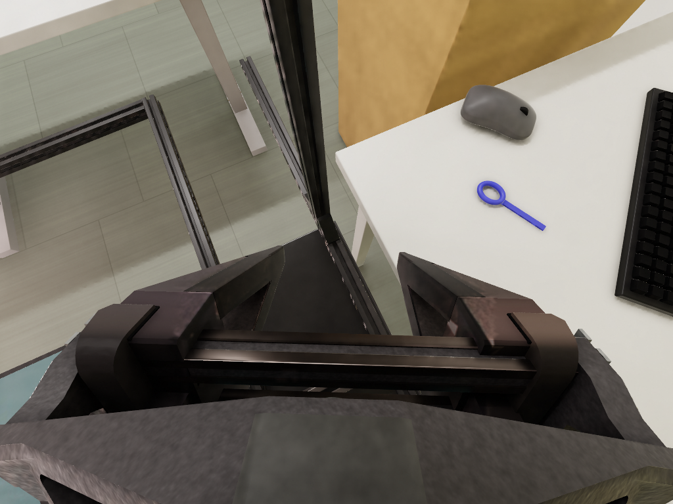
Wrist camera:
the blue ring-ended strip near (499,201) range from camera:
42.4 cm
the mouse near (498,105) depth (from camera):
43.2 cm
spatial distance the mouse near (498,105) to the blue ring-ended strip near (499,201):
14.5 cm
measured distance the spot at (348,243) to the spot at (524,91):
78.2 cm
